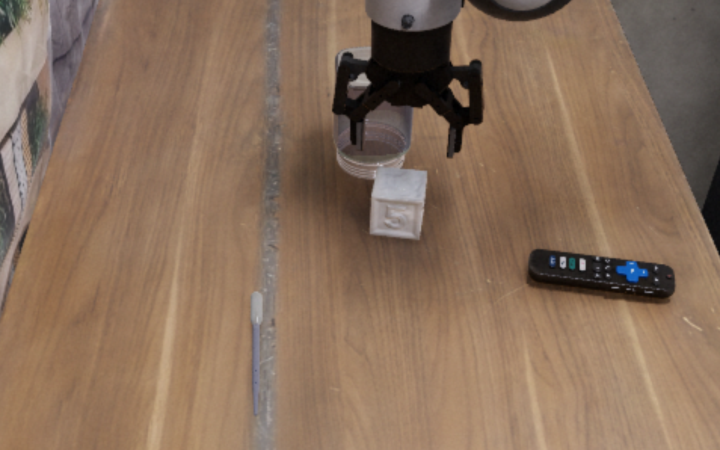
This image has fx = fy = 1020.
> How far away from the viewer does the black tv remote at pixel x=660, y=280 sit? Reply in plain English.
Somewhere near 1.047 metres.
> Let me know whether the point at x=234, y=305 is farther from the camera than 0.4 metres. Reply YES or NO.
YES
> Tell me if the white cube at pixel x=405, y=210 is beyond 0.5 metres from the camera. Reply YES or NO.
YES
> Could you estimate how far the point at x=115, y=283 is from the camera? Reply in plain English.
About 1.044 metres from the camera.
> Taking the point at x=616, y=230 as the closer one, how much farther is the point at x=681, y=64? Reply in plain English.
I'd say 0.958 metres.
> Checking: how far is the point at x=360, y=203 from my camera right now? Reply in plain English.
That's 1.155 metres.
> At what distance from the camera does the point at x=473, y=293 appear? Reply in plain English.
I'd estimate 1.051 metres.
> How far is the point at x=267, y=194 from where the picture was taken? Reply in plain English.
Roughly 1.163 metres.
